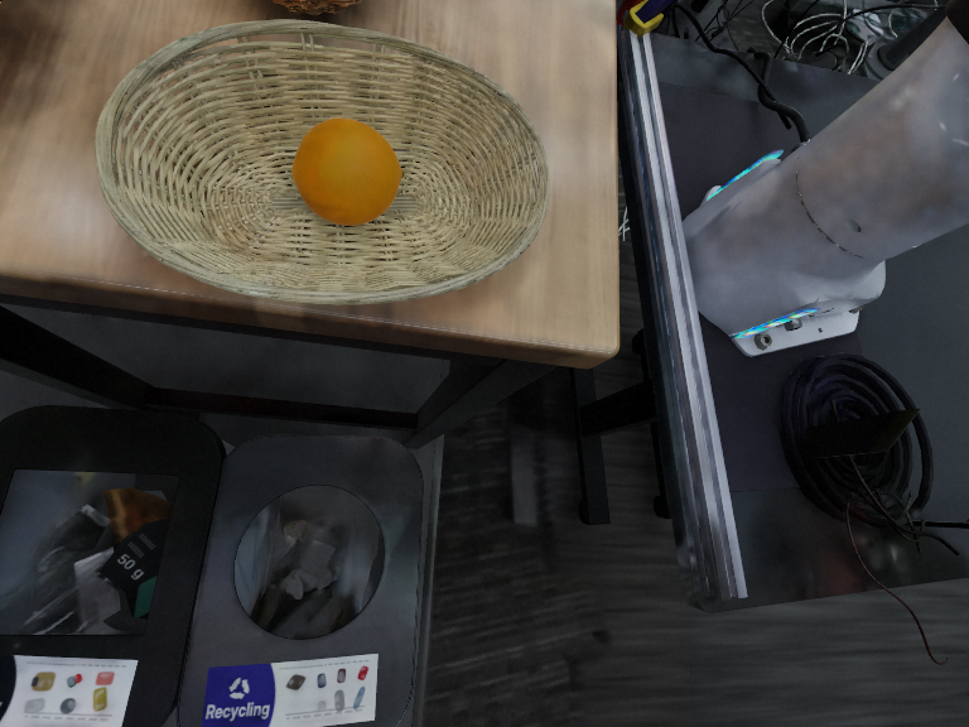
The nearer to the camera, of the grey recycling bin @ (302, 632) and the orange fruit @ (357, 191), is the orange fruit.
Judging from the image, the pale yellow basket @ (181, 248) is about 23.4 cm long.
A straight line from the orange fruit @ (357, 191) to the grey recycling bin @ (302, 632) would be 86.9 cm long.
